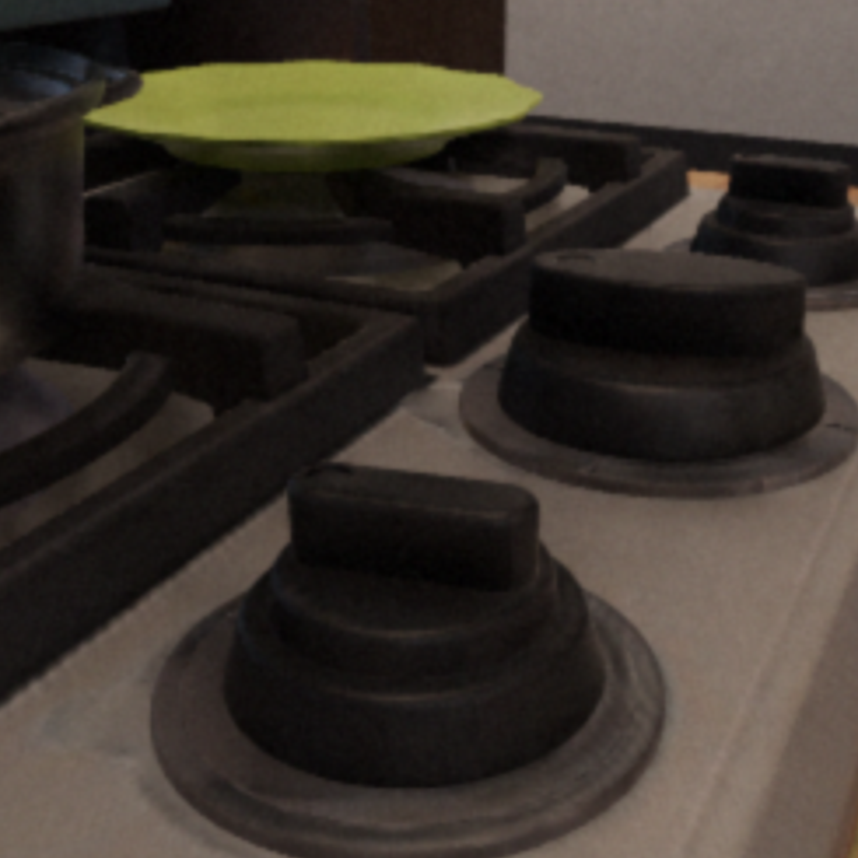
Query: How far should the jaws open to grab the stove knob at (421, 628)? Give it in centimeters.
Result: 3.4
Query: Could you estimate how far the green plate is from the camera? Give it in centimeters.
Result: 27.6
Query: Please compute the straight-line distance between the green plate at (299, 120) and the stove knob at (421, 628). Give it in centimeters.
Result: 18.9
